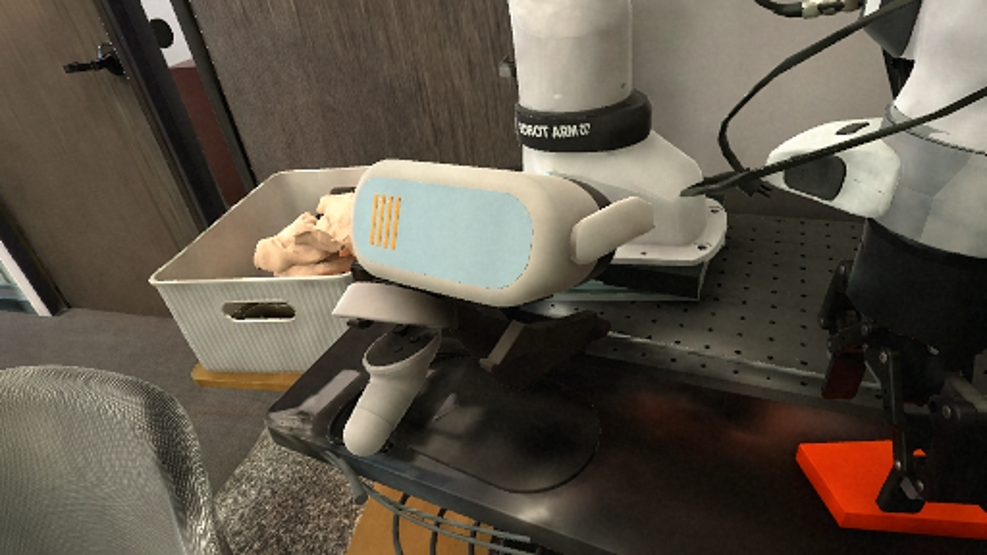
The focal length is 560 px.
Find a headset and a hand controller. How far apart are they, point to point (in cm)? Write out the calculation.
Headset: pixel (527, 214), depth ≈ 31.5 cm
Hand controller: pixel (390, 378), depth ≈ 42.5 cm
Gap in the image plane ≈ 14.8 cm
Depth gap = 42.5 − 31.5 = 11.0 cm
Total distance = √(gap in the image plane² + depth gap²) = √(14.8² + 11.0²) = 18.4 cm
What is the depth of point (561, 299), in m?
0.581
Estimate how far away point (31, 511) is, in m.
0.567
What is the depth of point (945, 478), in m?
0.272
